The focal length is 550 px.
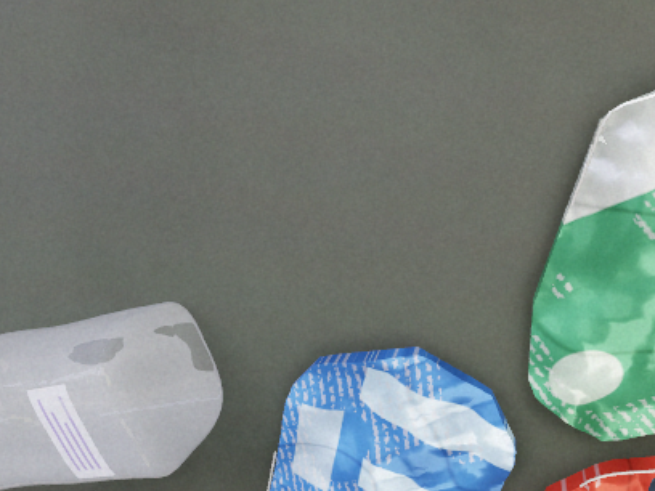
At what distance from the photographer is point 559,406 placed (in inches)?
8.02

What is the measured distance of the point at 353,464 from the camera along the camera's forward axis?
235 millimetres

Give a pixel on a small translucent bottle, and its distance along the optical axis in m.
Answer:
[143,379], 0.210 m

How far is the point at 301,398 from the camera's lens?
242 mm

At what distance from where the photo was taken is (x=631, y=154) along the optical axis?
174 millimetres

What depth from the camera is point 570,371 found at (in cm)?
19.8

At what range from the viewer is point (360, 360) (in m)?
0.227

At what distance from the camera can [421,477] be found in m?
0.230

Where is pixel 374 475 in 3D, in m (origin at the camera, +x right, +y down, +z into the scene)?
(0.022, 0.104, 0.233)

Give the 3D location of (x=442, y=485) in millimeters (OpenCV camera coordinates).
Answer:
(51, 107, 228)

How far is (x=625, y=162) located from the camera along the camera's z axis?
0.577ft

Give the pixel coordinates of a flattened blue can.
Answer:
[423,490]
